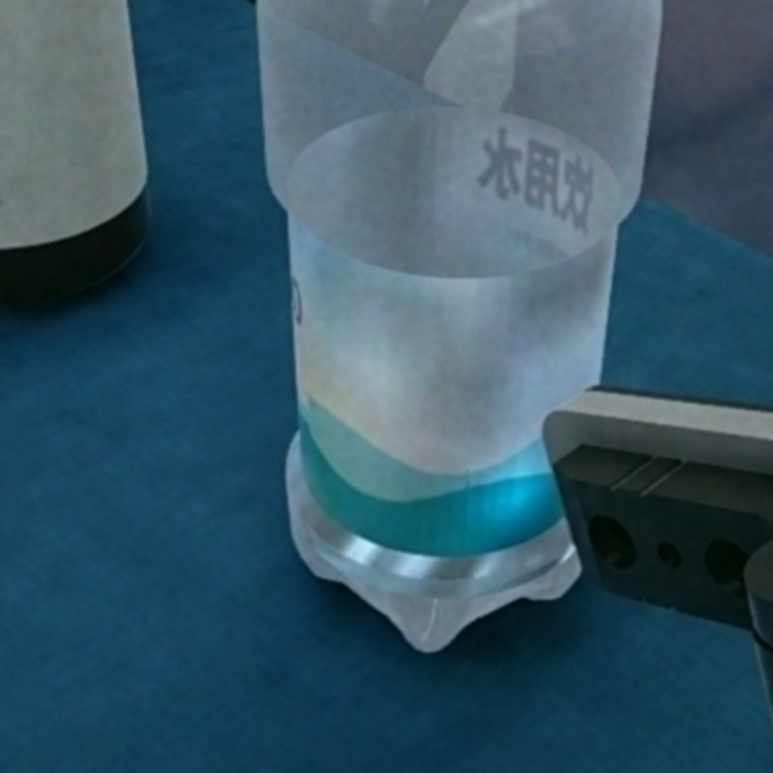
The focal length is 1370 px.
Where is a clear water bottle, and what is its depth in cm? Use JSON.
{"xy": [509, 24], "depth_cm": 18.3}
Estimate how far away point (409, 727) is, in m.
0.25
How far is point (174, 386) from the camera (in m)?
0.32
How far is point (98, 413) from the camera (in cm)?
31.2
